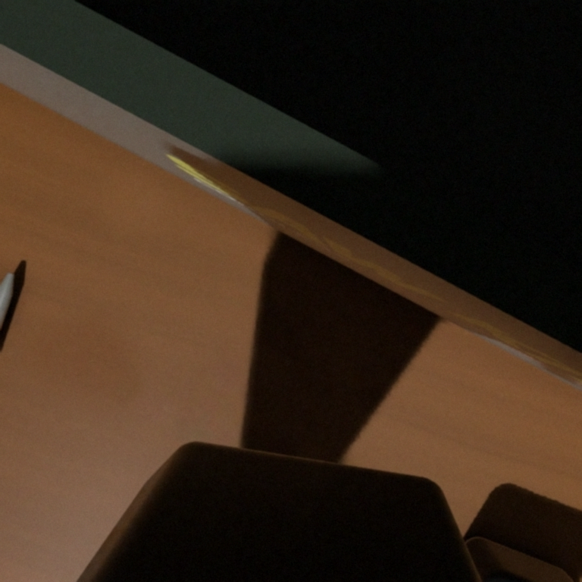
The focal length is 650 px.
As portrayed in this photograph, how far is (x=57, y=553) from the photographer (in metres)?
0.223

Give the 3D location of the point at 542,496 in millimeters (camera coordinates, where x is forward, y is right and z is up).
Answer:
(224, 86, -71)

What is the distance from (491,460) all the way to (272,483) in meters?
0.123

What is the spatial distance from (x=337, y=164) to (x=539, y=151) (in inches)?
5.43

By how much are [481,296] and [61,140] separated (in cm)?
16.5

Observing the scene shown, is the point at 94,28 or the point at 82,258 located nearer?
the point at 94,28

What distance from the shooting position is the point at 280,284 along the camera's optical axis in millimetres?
219

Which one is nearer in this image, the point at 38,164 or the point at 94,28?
the point at 94,28

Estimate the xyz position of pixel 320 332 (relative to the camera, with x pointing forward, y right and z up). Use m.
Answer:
(0.220, 0.010, -0.014)

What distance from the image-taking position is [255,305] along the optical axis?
0.721 feet

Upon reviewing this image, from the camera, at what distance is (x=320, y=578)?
0.309ft

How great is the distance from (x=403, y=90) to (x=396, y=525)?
14.4 cm

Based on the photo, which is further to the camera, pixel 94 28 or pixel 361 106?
pixel 361 106

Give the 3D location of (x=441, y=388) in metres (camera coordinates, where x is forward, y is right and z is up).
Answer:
(0.222, 0.051, -0.033)

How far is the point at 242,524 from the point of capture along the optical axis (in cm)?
10.7

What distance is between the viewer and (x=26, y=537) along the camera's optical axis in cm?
22.2

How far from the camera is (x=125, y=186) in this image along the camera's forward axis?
0.217m

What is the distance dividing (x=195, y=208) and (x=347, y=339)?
0.222 ft

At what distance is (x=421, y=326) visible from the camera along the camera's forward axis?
0.221 metres

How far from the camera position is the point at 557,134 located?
0.695 ft

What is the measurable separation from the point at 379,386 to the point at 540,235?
7.3cm
